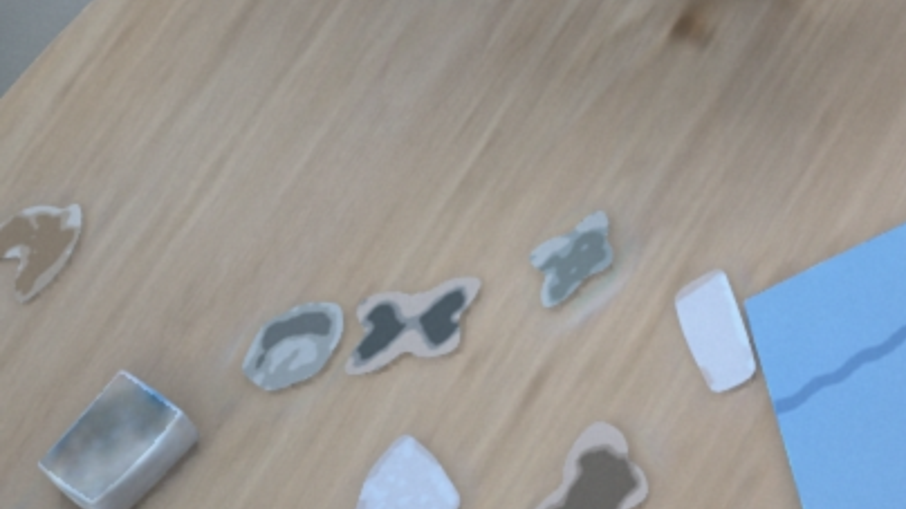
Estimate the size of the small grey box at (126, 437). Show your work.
Physical size: about 6.5 cm
Opposite edges: (69, 497), (165, 398)
Apparent size = sqrt((165 - 69)^2 + (497 - 398)^2) = 138 px
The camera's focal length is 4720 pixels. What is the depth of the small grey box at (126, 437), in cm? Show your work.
Depth = focal length * physical size / apparent size = 4720 * 6.5 / 138 = 222.3 cm
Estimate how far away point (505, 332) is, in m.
2.199
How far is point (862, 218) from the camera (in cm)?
213.4
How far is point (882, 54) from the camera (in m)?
2.198
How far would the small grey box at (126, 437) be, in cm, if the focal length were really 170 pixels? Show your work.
Depth = focal length * physical size / apparent size = 170 * 6.5 / 138 = 8.0 cm
